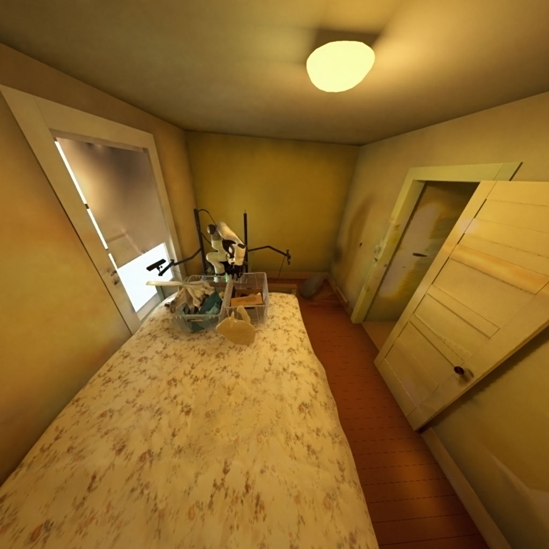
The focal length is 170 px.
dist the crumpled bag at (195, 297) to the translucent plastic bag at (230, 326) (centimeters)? 38.8 cm
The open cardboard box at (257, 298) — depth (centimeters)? 149.2 cm
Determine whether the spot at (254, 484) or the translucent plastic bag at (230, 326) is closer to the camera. the spot at (254, 484)
